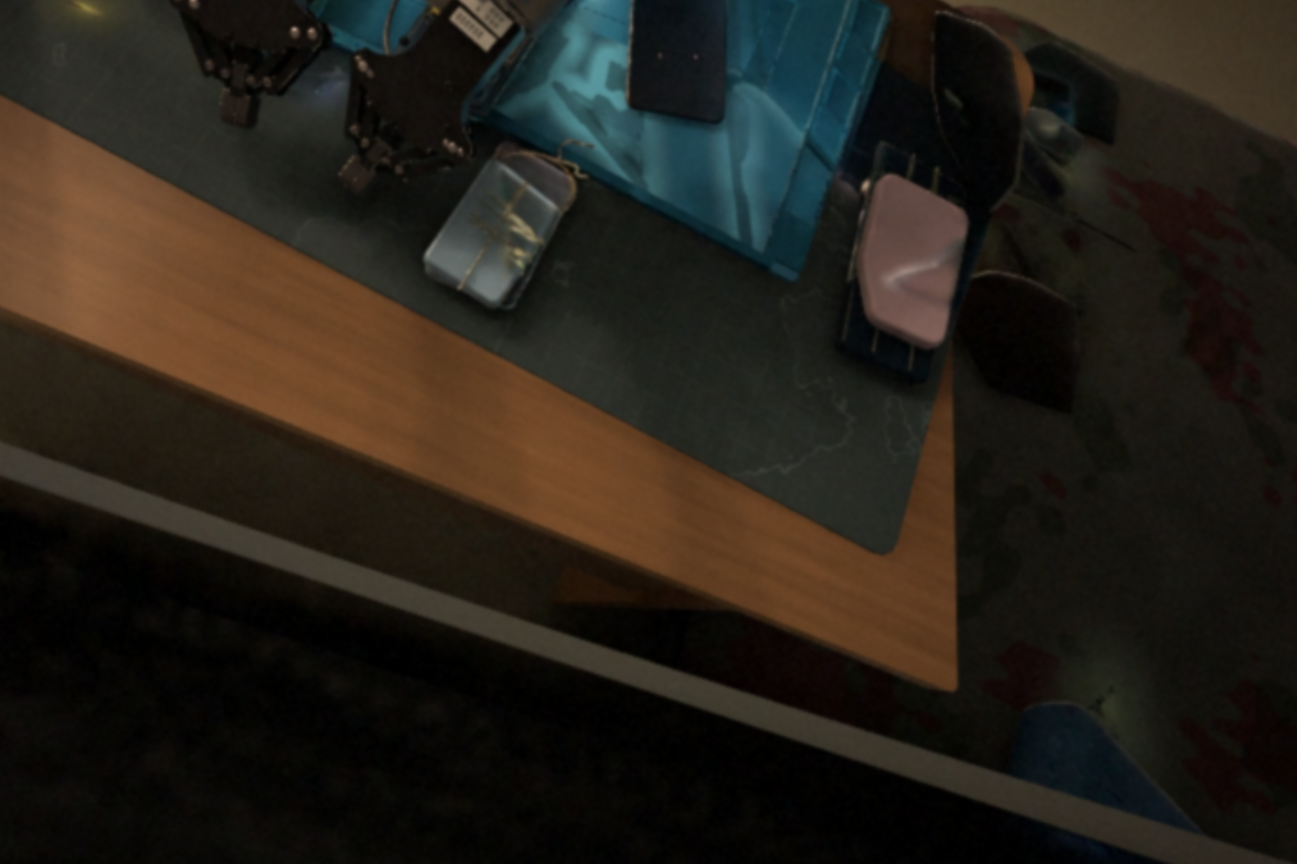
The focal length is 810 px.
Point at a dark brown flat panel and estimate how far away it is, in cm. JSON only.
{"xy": [1038, 341], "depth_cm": 105.1}
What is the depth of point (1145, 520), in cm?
105.4
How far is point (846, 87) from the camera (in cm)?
66.5
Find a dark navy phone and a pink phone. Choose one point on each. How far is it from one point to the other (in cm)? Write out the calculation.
Dark navy phone: at (676, 23), depth ≈ 63.4 cm
Pink phone: at (910, 285), depth ≈ 59.8 cm
Difference in the image plane ≈ 26.8 cm
Depth difference = 63.4 - 59.8 = 3.6 cm
Distance = √(difference in the image plane² + depth difference²) = √(26.8² + 3.6²) = 27.0 cm
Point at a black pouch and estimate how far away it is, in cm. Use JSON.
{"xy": [989, 78], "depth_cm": 69.5}
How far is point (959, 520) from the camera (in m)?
0.988
